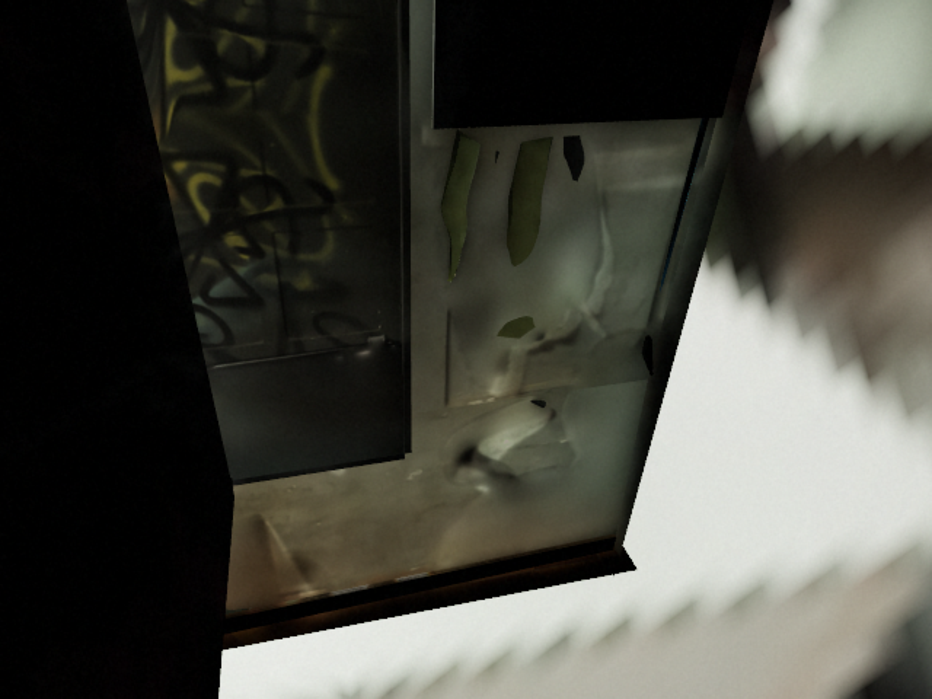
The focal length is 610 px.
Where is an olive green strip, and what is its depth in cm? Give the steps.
Pixel: (527, 163)
Endpoints: (515, 266), (535, 139)
Apparent size = √((535 - 515)² + (266 - 139)²) = 129 px
Physical size ≈ 27.2 cm
Depth = focal length × physical size / apparent size = 610 × 27.2 / 129 = 128.6 cm
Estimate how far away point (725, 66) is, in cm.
121.4
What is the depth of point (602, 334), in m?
1.531
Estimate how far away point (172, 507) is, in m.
0.769
